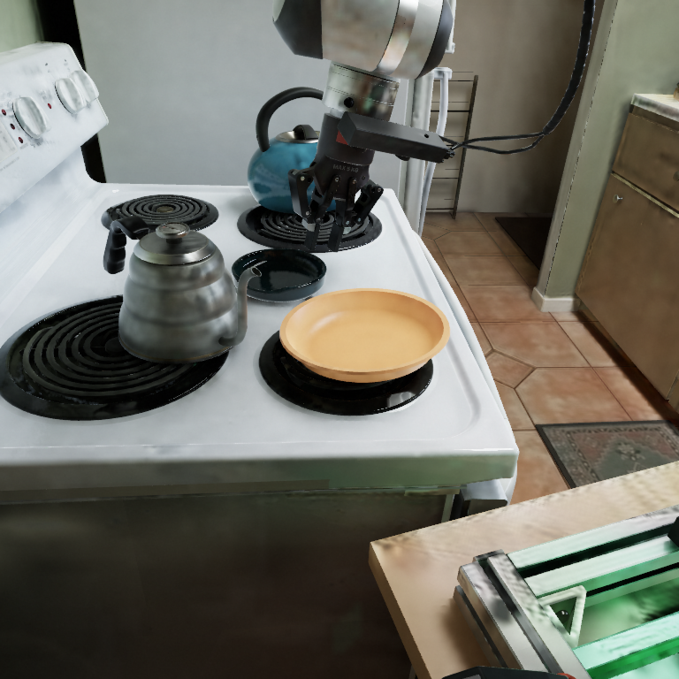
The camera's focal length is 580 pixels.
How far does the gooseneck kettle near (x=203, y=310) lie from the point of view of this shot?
~23.4 in

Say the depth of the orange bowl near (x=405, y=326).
~26.1 in

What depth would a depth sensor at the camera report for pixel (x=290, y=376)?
~25.3 in

